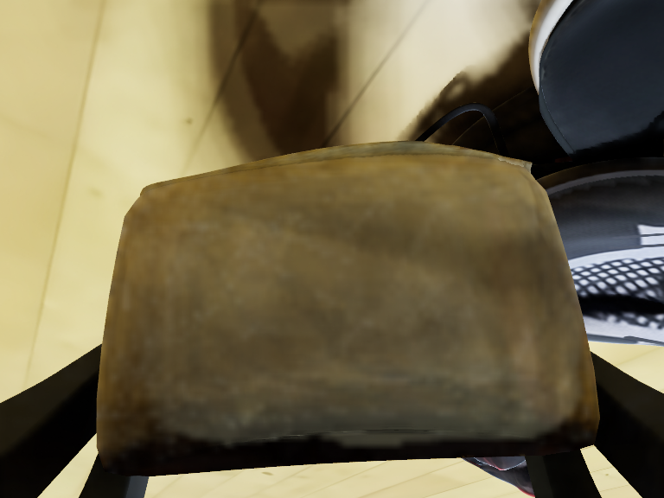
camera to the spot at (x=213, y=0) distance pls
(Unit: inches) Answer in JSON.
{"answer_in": 9}
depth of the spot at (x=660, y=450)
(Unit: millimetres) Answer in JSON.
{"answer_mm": 64}
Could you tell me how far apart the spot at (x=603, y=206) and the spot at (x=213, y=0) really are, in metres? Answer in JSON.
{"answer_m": 0.18}
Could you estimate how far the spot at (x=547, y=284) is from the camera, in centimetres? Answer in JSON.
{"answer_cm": 6}
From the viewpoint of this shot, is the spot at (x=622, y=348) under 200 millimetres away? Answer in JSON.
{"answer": false}
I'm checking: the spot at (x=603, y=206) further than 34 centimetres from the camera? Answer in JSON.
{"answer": false}
